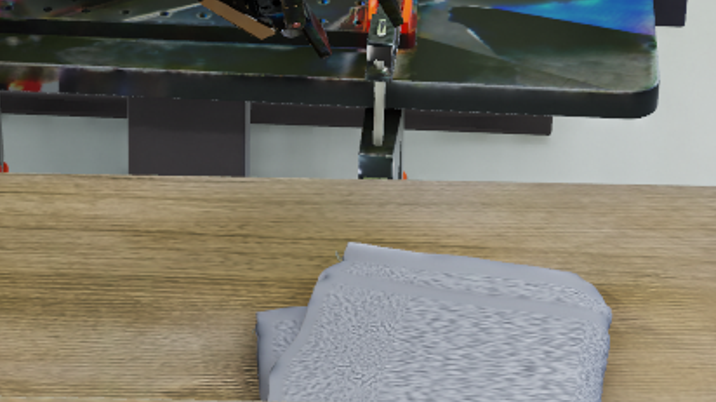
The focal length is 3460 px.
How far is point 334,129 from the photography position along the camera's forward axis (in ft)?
11.44

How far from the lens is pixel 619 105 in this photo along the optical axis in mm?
2209

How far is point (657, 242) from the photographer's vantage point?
6.812ft

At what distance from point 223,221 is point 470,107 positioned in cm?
21.5

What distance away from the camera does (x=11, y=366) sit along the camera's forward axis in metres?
1.95

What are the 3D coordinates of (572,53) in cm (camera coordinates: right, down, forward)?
(13.9, -9.6, 224.3)

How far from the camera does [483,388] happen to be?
6.273 ft

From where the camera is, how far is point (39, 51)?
87.58 inches

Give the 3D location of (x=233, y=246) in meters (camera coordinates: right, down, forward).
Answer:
(-0.074, 0.027, 2.059)

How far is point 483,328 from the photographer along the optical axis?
6.429ft

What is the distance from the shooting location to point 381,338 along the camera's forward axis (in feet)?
6.39

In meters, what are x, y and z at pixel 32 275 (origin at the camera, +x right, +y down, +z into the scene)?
(-0.189, 0.044, 2.028)

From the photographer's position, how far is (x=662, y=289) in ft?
6.68
